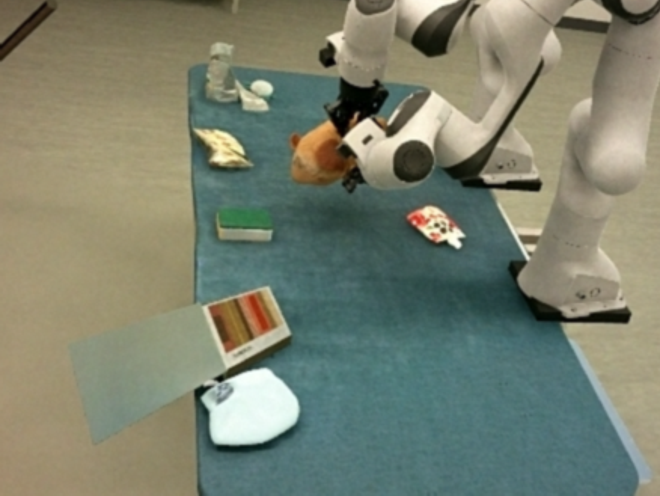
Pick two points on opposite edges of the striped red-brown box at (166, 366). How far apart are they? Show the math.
Real size ≈ 35.9 cm
Endpoints: (80, 394), (288, 329)
Apparent size = √((288 − 80)² + (394 − 329)²) = 218 px
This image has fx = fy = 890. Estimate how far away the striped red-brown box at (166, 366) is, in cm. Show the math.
Depth = focal length × real size ÷ apparent size = 890 × 35.9 ÷ 218 = 146.6 cm
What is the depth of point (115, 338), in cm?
142.4
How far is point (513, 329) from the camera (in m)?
1.697
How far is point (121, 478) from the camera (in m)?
2.130
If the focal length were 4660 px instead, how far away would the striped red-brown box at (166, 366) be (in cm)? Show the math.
Depth = focal length × real size ÷ apparent size = 4660 × 35.9 ÷ 218 = 767.4 cm
